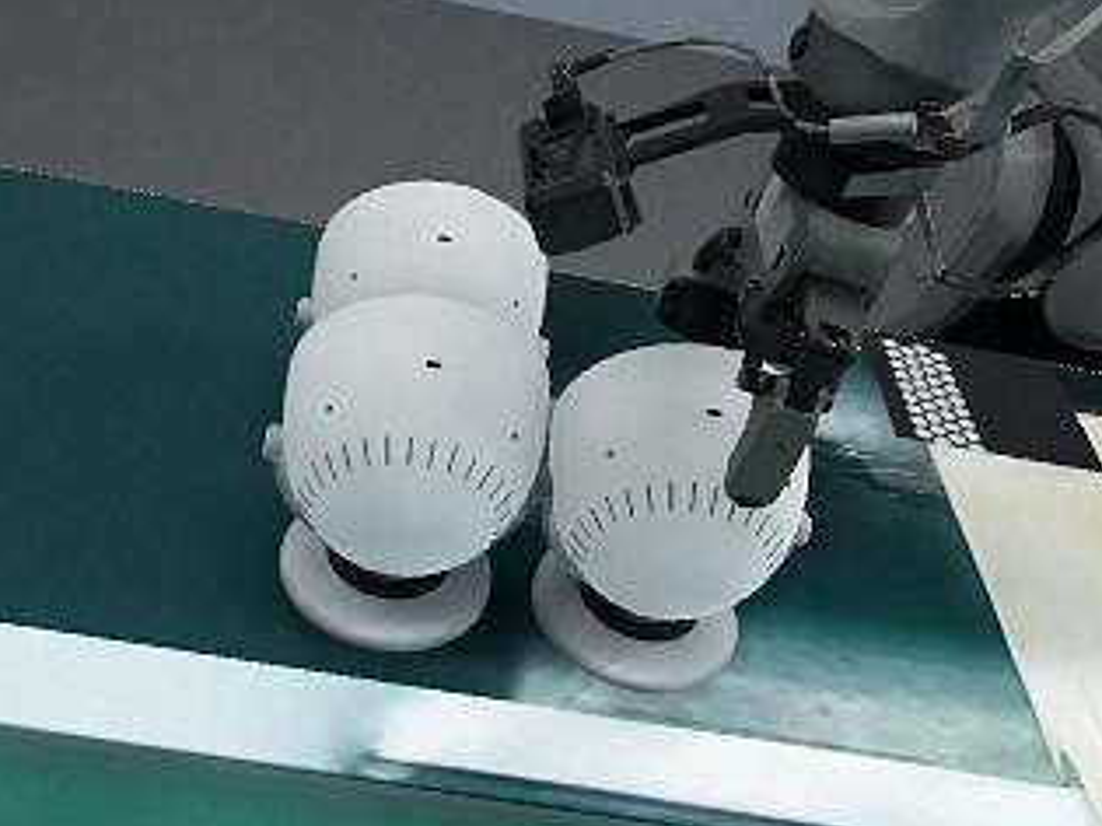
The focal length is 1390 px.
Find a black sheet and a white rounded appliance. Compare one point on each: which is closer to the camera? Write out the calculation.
Black sheet: pixel (939, 390), depth: about 85.5 cm
White rounded appliance: pixel (446, 460), depth: about 55.3 cm
Depths: 55.3 < 85.5
Answer: white rounded appliance
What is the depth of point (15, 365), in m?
0.71
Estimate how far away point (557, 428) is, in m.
0.60
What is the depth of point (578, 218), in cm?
47.9
